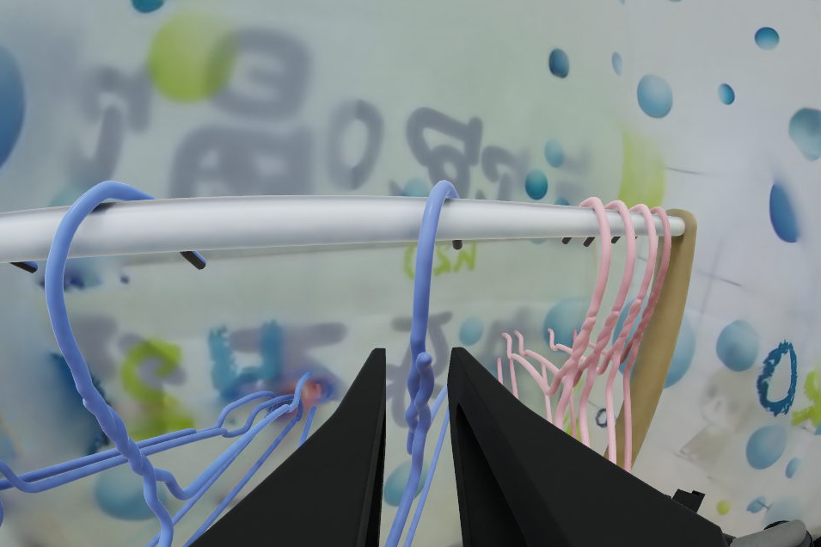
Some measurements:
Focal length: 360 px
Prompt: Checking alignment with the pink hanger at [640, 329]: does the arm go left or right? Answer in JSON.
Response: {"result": "right"}

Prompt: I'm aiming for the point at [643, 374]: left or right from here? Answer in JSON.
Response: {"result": "right"}

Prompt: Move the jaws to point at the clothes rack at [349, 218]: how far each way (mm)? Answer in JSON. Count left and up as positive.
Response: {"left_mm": 17, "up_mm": 38}

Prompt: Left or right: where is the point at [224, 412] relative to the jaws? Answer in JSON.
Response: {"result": "left"}

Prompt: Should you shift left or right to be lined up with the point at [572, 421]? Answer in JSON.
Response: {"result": "right"}

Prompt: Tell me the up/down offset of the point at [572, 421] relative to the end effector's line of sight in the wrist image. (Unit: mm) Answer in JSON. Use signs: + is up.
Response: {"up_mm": -186}

